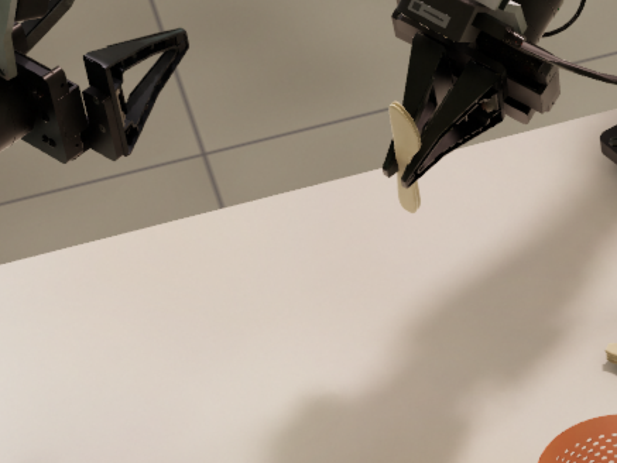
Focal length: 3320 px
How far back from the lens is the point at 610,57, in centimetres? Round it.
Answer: roughly 365 centimeters
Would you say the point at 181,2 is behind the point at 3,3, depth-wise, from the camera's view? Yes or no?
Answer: yes
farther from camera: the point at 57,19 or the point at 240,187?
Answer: the point at 240,187
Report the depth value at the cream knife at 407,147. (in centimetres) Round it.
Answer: roughly 191 centimeters
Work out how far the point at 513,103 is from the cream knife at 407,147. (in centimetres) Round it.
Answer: roughly 9 centimeters
